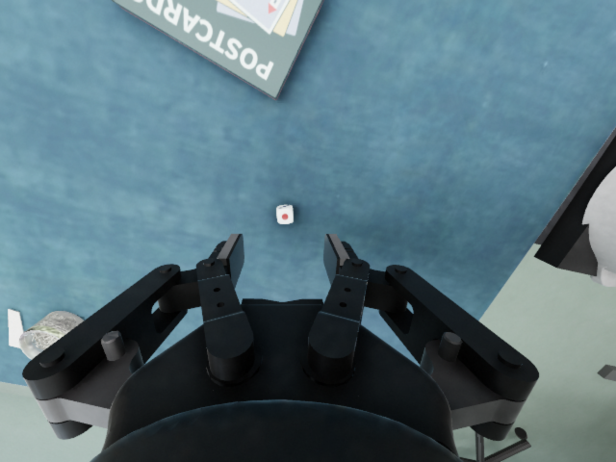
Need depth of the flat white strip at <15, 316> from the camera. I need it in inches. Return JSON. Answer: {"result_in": 11.0}
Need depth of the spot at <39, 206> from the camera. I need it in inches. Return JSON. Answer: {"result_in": 9.2}
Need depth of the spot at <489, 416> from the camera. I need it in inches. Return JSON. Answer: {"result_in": 2.8}
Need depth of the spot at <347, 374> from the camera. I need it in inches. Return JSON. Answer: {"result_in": 2.5}
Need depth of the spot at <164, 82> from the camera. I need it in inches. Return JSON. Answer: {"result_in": 8.1}
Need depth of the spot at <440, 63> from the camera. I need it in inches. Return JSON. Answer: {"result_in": 8.8}
